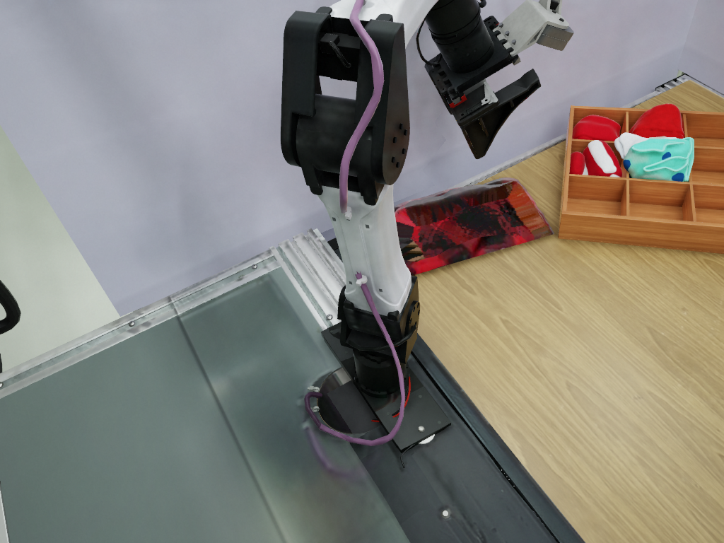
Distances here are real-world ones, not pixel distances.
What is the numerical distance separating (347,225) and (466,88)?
0.263m

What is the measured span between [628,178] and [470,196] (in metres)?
0.228

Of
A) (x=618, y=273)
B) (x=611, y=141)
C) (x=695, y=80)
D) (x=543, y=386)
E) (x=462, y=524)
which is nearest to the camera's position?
(x=462, y=524)

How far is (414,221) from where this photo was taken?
1004 millimetres

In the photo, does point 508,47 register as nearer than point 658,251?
Yes

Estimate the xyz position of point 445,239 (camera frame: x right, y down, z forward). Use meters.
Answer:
(0.123, -0.047, 0.979)

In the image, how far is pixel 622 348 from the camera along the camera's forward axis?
83.5 cm

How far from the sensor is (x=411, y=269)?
3.117ft

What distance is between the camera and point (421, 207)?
1.023m

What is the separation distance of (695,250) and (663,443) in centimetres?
30.8

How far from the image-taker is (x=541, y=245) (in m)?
0.964

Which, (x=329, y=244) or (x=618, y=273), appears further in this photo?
(x=329, y=244)

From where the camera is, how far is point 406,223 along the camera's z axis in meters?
1.004

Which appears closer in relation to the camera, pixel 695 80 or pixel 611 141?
pixel 611 141

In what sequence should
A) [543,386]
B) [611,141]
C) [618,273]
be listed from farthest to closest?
1. [611,141]
2. [618,273]
3. [543,386]

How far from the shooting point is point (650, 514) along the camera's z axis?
2.291ft

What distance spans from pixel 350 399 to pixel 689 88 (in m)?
0.829

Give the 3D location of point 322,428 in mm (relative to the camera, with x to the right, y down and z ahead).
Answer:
(-47, 184, 786)

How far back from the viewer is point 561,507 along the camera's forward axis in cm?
71.4

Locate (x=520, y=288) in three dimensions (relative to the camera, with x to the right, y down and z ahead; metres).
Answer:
(0.218, 0.024, 0.916)

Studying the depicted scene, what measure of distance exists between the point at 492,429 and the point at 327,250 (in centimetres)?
37.0

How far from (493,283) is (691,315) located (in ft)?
0.833

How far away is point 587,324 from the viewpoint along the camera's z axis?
0.865 metres
